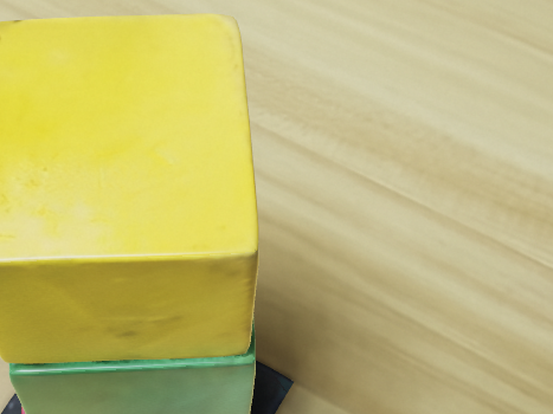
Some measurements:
Point 171,382 and the yellow block at 91,235 differ in depth, and the closer of them is the yellow block at 91,235.
Depth-wise, of point 528,114 and point 52,362, the nearer is point 52,362.
The depth of the green block at 174,395 is 0.18m.
In camera coordinates, point 291,6 has a depth of 0.30m.
